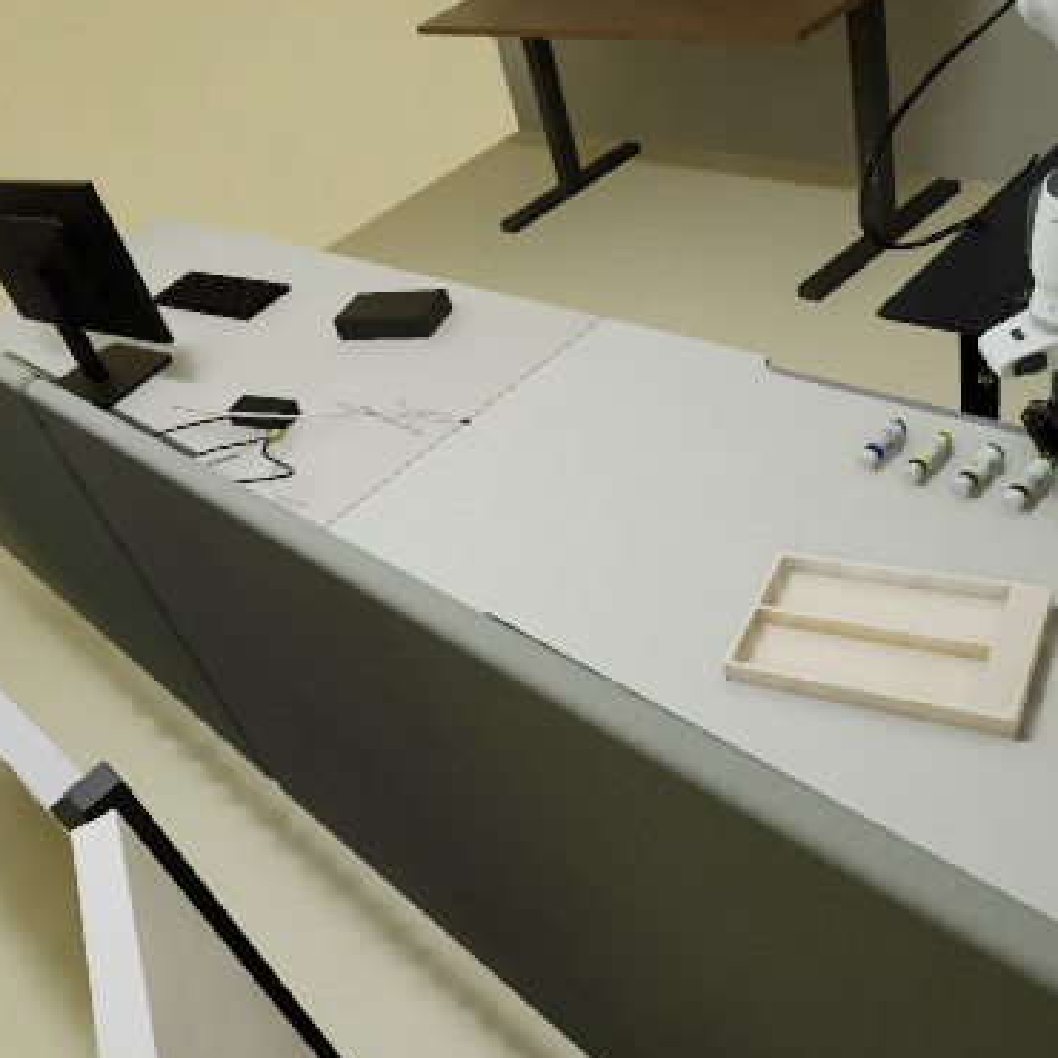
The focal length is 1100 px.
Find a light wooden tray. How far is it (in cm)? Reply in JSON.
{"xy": [982, 676], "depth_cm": 107.2}
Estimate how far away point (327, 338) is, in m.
2.08
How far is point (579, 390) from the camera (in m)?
1.68
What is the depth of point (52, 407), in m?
1.21
